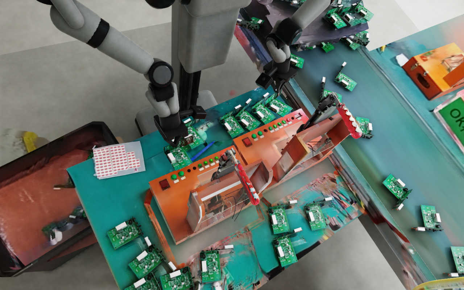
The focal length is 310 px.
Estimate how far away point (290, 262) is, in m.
0.957
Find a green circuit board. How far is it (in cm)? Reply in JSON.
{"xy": [180, 161], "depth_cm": 91.9}
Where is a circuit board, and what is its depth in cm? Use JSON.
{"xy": [276, 214], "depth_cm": 101.4}
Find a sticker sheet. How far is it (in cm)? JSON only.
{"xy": [115, 161], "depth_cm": 99.9}
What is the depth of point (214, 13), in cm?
84.6
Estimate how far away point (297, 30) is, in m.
0.888
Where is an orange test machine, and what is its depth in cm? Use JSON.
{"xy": [288, 151], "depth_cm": 85.3}
